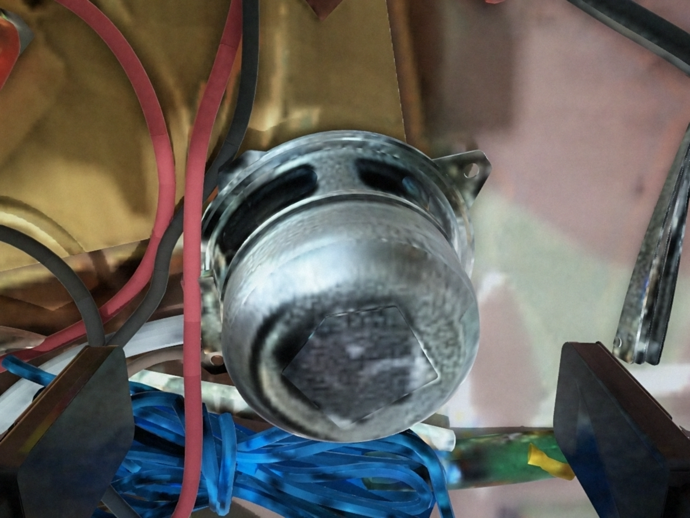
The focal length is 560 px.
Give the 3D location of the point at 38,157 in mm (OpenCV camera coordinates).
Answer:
(-90, -30, 164)

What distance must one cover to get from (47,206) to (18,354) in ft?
0.155

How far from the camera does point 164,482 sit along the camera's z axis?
17.4 centimetres

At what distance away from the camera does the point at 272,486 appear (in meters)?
0.179

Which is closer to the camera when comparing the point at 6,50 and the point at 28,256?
the point at 6,50

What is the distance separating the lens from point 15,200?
167 mm

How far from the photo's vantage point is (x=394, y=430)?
0.141m

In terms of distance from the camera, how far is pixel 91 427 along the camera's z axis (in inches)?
3.67

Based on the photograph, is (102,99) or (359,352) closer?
(359,352)

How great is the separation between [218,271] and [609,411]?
0.105 m

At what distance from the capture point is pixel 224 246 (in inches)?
6.09

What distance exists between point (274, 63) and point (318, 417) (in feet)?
0.320

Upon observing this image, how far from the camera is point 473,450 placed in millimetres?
184

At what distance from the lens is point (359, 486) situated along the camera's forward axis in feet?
0.610

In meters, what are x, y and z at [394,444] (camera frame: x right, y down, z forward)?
(0.015, 0.058, 0.173)

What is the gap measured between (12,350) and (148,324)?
0.148 ft
